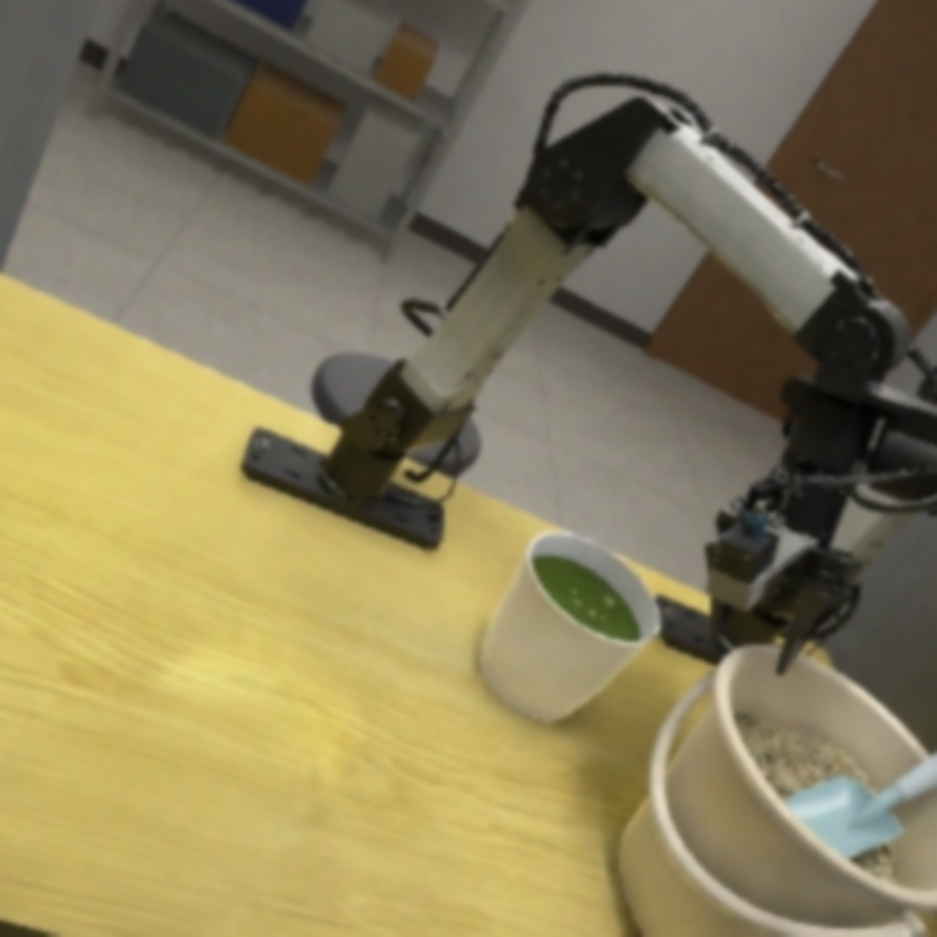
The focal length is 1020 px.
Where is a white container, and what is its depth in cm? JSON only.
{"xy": [531, 657], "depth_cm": 83.0}
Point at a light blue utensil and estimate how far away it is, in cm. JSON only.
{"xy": [858, 829], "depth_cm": 76.7}
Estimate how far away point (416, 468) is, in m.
1.094
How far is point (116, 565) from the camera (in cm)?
75.4
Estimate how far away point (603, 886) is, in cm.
76.1
